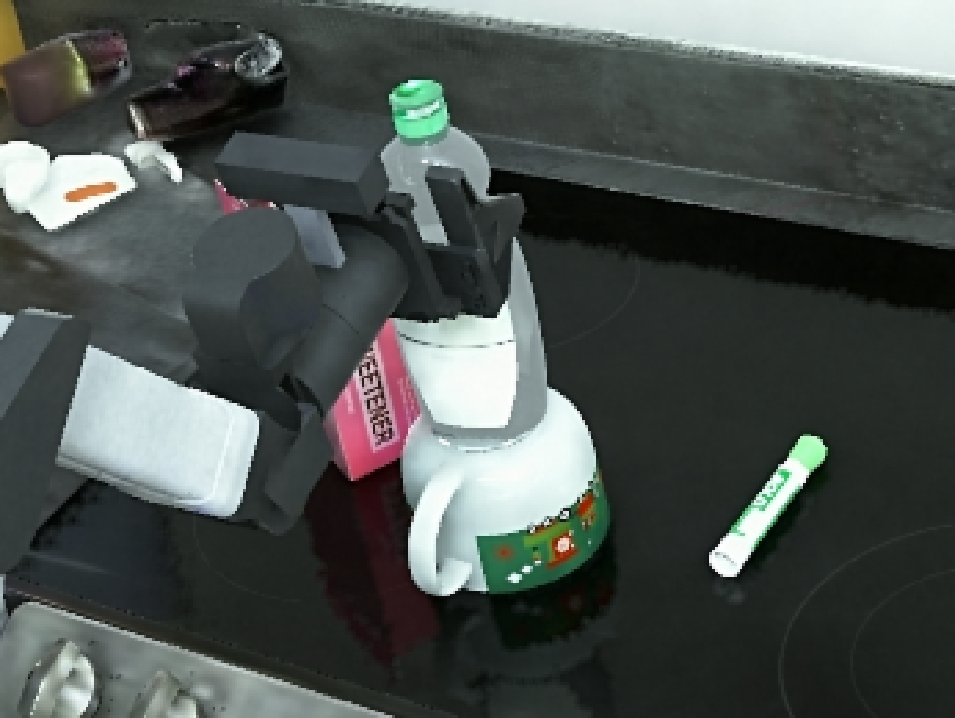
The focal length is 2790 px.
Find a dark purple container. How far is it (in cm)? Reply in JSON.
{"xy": [103, 70], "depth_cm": 229.9}
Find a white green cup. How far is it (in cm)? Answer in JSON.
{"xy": [550, 487], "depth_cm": 164.8}
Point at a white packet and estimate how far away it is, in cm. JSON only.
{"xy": [73, 189], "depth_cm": 217.9}
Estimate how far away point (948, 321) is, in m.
1.809
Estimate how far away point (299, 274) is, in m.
1.435
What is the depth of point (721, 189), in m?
2.010
